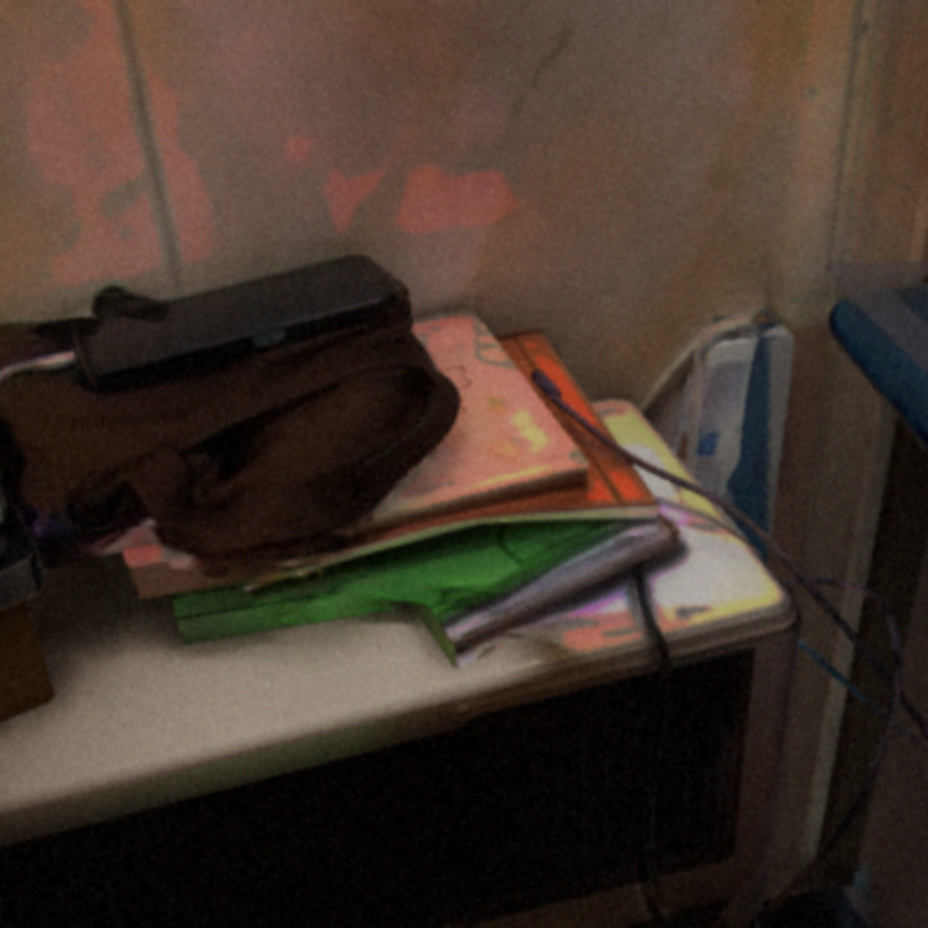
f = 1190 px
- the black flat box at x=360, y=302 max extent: 173 mm
